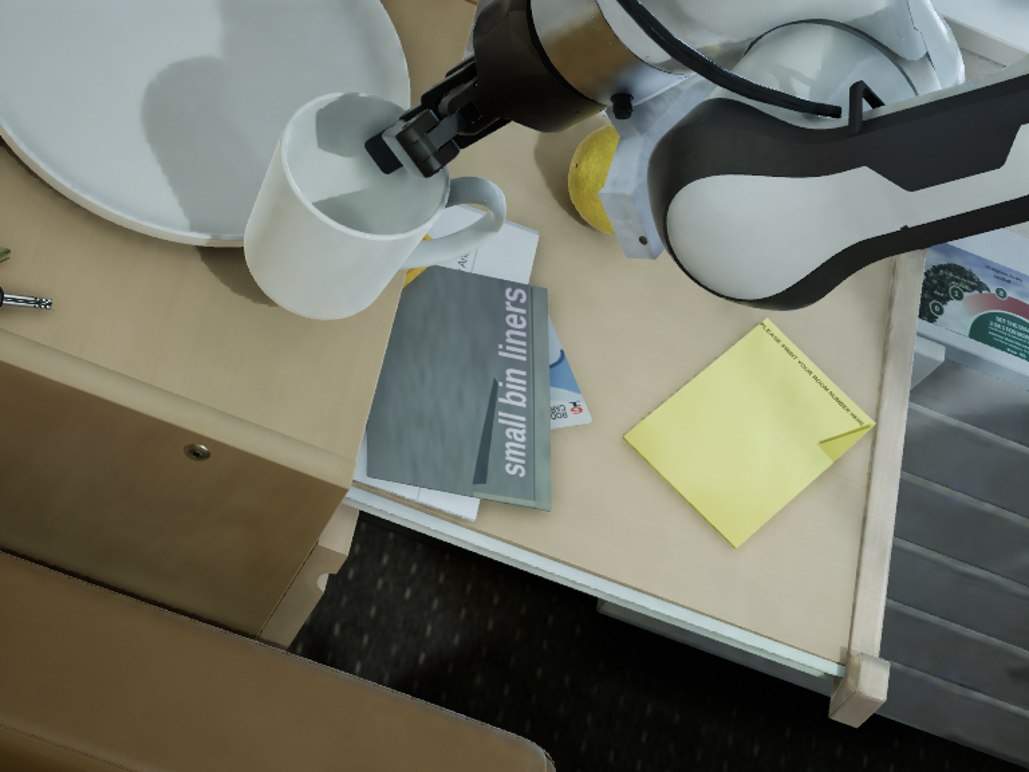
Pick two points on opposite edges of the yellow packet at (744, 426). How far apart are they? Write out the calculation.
Real size ≈ 9.3 cm
Opposite edges: (698, 374), (801, 490)
Size in the image = √((801 - 698)² + (490 - 374)²) = 155 px
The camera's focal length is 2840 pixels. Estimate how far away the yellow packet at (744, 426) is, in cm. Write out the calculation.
Depth = focal length × real size / size in the image = 2840 × 9.3 / 155 = 170.4 cm
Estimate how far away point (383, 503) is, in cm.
156.7
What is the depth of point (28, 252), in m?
1.525
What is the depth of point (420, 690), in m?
2.333
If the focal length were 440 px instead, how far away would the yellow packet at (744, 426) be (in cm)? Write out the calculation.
Depth = focal length × real size / size in the image = 440 × 9.3 / 155 = 26.4 cm
